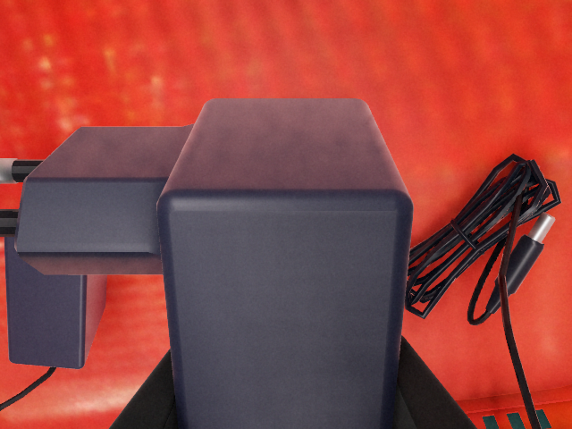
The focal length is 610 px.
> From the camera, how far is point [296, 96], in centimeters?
22.7 cm
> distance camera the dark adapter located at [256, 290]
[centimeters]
6.8 cm
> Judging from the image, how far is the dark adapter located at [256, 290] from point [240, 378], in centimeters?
1.3 cm
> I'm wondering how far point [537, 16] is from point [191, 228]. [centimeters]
19.2 cm
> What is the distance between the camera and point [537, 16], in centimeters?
21.3 cm
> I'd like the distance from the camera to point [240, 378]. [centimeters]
7.3 cm
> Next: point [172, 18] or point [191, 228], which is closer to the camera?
Point [191, 228]
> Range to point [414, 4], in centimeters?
21.2 cm
